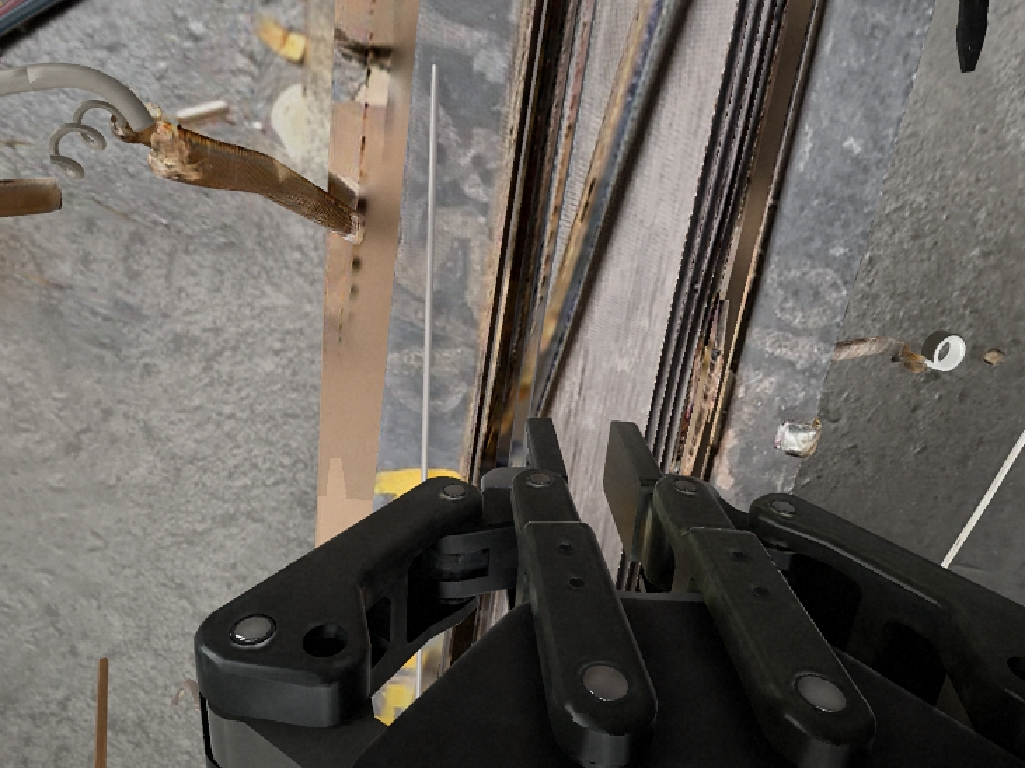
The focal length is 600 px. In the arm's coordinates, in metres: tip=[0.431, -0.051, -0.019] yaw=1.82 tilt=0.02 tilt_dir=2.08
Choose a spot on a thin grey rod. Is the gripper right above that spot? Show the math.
Thin grey rod: at (436, 84)
Going straight down, the gripper lands at: (549, 376)
Error right in the image ≈ -0.049 m
Error up in the image ≈ 0.104 m
Image right, in the arm's axes = (cos(yaw), sin(yaw)) = (cos(1.82), sin(1.82)) = (-0.247, 0.969)
Image up, in the arm's axes = (-sin(yaw), cos(yaw)) = (-0.969, -0.247)
Move = error right · image right + error up · image up = -0.049 · (-0.247, 0.969) + 0.104 · (-0.969, -0.247) = (-0.089, -0.073) m
New position = tip + move = (0.431, -0.051) + (-0.089, -0.073) = (0.342, -0.124) m
Length of the move = √((-0.089)² + (-0.073)²) = 0.115 m
Lined up (within 0.02 m)? 0.115 ≥ 0.02, so no
